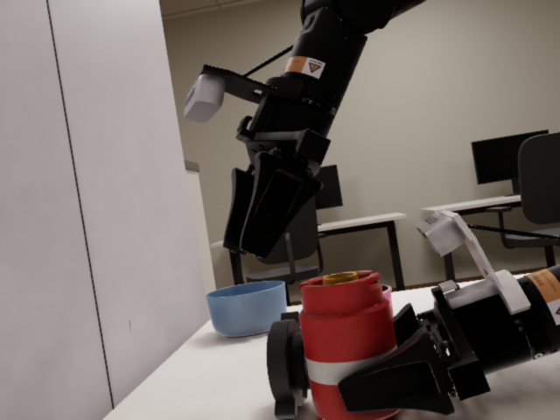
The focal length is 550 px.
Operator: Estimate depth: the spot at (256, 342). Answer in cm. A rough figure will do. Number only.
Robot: 69
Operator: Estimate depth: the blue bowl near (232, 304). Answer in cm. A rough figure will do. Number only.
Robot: 72
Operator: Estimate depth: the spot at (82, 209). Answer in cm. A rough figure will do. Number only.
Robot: 54
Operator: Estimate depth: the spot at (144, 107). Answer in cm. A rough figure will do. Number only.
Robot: 78
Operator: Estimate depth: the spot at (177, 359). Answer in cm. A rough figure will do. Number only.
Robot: 67
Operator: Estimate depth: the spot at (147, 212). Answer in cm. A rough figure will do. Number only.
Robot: 72
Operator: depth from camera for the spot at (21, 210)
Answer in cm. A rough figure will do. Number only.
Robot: 44
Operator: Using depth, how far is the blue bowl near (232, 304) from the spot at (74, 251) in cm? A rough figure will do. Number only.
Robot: 26
